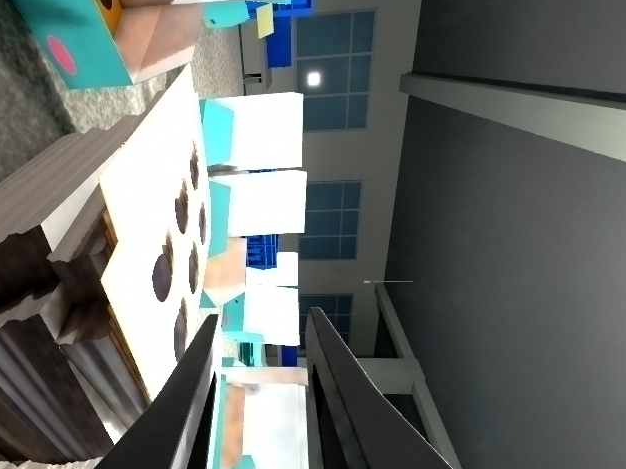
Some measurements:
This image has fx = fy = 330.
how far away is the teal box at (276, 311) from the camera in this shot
110.0 centimeters
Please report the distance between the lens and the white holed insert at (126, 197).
11.5 centimeters
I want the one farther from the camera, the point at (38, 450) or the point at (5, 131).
The point at (5, 131)
